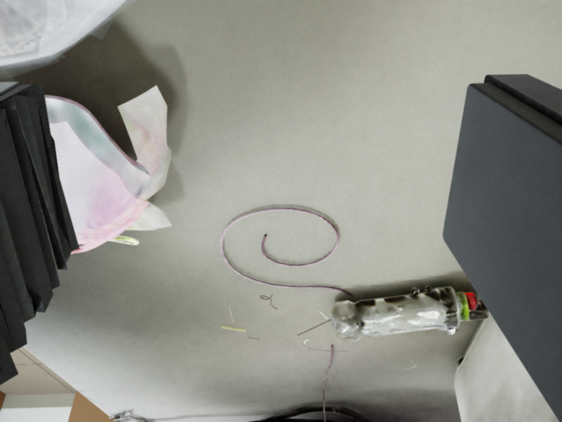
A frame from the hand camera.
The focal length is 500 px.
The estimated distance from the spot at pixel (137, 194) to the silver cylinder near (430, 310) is 17.6 centimeters.
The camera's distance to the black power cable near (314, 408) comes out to 45.2 centimeters.
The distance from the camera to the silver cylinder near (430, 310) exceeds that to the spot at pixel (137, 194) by 9.5 centimeters.
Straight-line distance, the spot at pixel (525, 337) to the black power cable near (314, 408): 42.4 centimeters.
